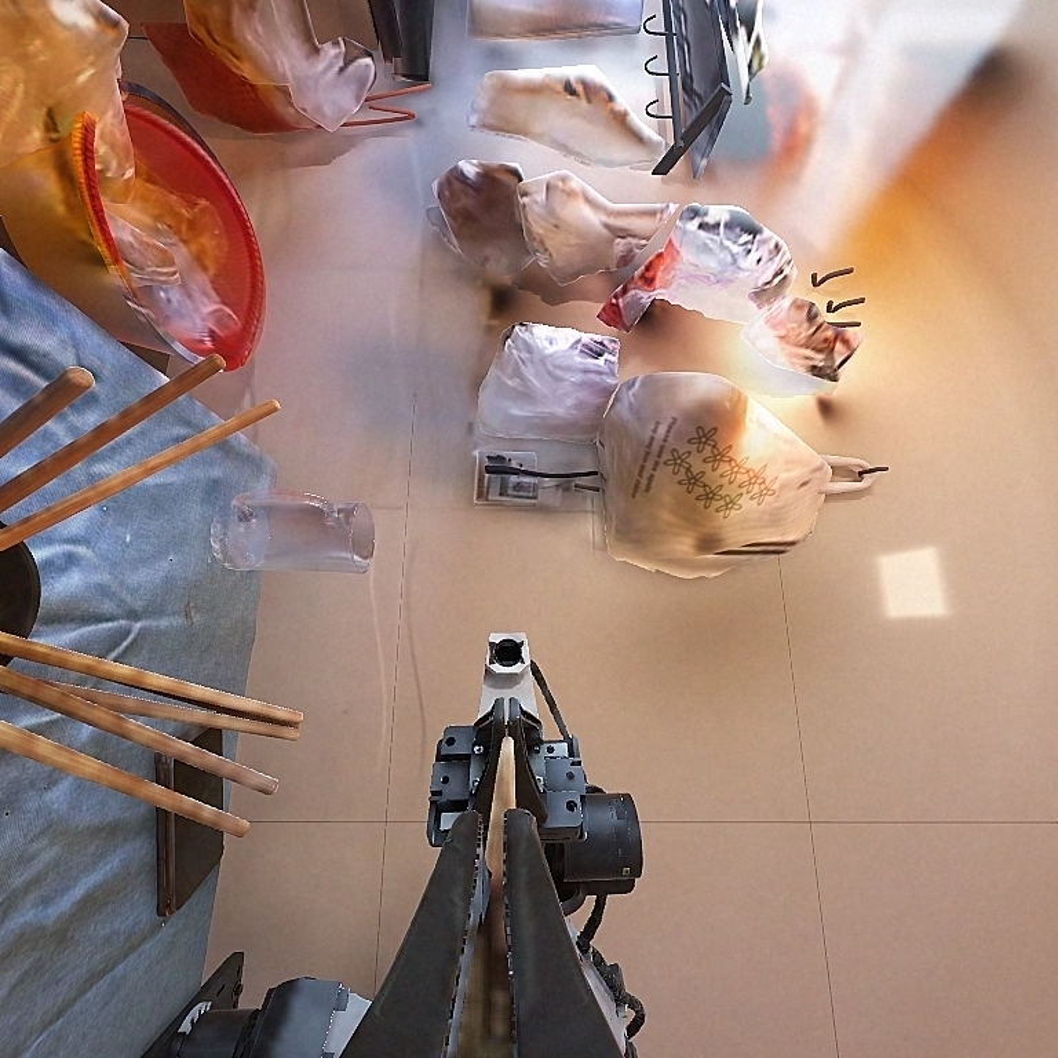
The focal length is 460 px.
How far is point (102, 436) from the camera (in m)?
0.17
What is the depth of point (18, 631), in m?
0.21
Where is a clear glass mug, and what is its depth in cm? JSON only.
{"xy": [296, 537], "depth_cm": 49.2}
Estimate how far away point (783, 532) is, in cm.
70.4
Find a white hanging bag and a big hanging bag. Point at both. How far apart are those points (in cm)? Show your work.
White hanging bag: pixel (531, 383), depth ~ 67.1 cm
Big hanging bag: pixel (663, 434), depth ~ 58.3 cm
Gap in the image plane ~ 19.2 cm
Depth gap = 67.1 - 58.3 = 8.8 cm
Total distance = sqrt(gap in the image plane**2 + depth gap**2) = sqrt(19.2**2 + 8.8**2) = 21.1 cm
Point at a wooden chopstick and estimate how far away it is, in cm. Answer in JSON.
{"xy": [51, 513], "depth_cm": 19.6}
